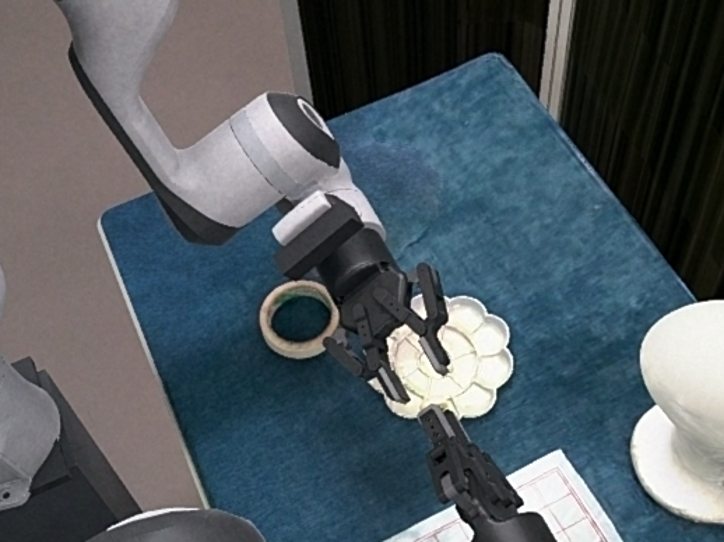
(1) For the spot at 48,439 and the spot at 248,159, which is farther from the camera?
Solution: the spot at 48,439
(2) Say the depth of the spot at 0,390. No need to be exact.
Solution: 105 cm
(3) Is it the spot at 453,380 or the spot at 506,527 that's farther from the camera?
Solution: the spot at 453,380
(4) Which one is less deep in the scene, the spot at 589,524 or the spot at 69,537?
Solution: the spot at 589,524
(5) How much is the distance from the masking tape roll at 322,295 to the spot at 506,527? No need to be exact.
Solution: 46 cm
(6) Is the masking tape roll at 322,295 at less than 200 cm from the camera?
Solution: yes
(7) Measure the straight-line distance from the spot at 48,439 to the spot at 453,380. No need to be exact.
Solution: 47 cm
